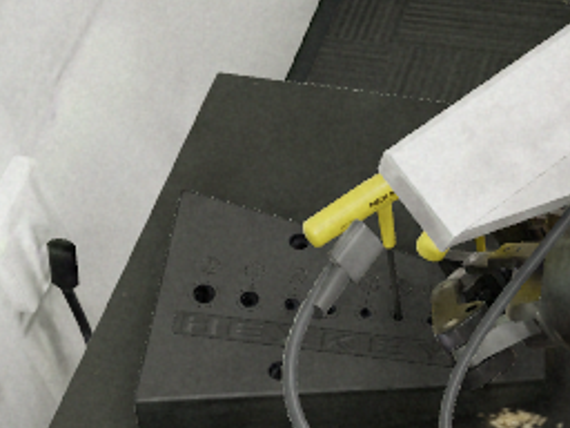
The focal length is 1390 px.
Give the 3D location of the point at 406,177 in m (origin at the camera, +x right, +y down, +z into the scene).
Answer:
(0.039, -0.012, 0.447)

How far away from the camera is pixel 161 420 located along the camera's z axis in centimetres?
66.6

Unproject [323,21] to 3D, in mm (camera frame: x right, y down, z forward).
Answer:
(53, -261, 1876)

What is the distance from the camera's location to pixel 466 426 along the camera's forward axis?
673mm

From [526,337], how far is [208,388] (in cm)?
17.9

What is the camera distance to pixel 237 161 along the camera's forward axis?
2.624ft

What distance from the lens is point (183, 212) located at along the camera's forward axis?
72.3 centimetres

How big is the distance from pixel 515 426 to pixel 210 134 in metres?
0.259

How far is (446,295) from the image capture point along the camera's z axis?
58.0cm

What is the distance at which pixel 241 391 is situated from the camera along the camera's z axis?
0.661 meters

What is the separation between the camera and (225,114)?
824 mm

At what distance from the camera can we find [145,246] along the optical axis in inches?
30.46

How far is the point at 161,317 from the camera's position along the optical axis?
2.247 feet

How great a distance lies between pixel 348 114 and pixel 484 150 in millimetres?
358

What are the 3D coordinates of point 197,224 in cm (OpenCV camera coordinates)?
(-4.6, 0.5, 71.9)
